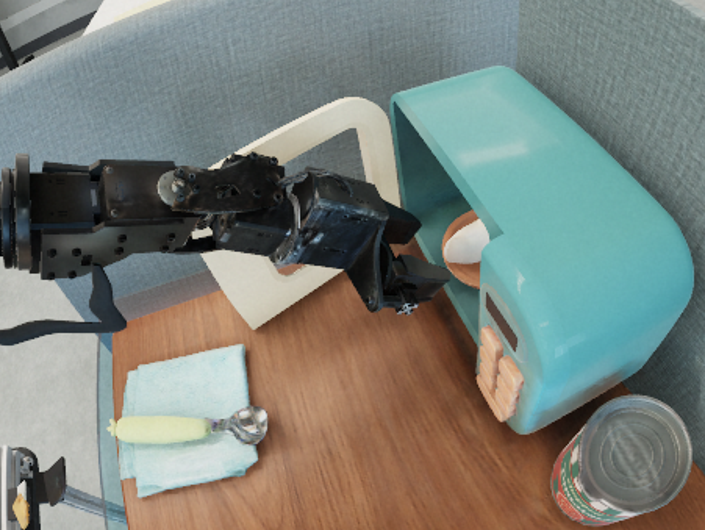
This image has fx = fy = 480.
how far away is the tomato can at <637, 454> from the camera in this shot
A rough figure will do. Approximately 21 cm.
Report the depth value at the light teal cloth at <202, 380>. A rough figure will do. The depth is 37 cm.
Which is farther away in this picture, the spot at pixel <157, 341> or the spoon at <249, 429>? The farther one is the spot at pixel <157, 341>.
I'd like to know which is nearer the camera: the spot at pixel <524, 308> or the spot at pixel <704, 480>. That's the spot at pixel <524, 308>.
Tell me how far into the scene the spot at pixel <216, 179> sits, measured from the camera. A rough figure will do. Looks like 22 cm.
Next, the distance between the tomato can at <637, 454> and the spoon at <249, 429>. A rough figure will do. I get 26 cm.
